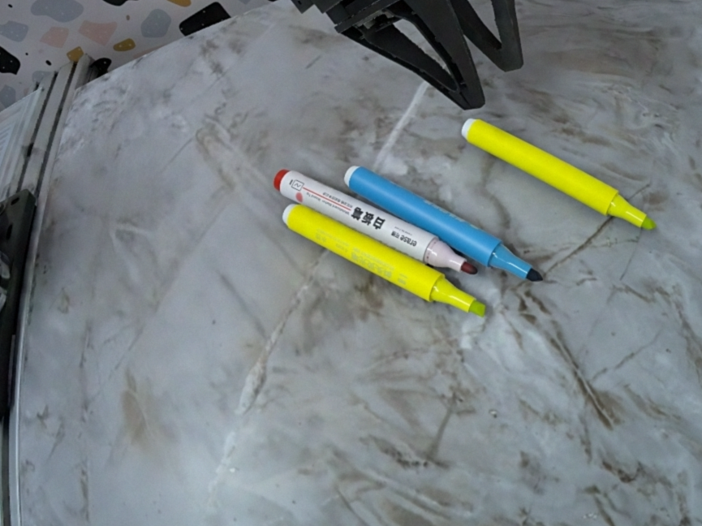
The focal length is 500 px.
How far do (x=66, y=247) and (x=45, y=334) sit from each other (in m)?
0.069

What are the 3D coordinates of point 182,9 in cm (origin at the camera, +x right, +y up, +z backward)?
(-19.1, 27.7, -48.2)

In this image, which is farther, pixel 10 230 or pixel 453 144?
pixel 10 230

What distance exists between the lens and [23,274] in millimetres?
330

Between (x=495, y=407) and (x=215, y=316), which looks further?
(x=215, y=316)

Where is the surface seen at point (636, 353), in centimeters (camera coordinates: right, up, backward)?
(13.2, -4.4, -20.3)

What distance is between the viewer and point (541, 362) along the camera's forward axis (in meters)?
0.215

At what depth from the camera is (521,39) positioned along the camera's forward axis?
1.064 feet

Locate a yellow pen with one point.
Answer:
[430, 284]

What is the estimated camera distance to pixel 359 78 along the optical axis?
0.339 m

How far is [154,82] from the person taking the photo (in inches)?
16.06

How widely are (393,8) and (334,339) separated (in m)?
0.158

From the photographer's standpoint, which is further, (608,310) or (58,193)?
(58,193)

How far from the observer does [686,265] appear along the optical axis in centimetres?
21.6

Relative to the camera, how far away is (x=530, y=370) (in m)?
0.214

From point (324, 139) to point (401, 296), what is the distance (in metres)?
0.126

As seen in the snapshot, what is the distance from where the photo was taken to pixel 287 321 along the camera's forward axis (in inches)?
10.14

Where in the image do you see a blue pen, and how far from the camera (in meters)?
(380, 185), 0.267 meters

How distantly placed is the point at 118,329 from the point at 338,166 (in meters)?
0.169
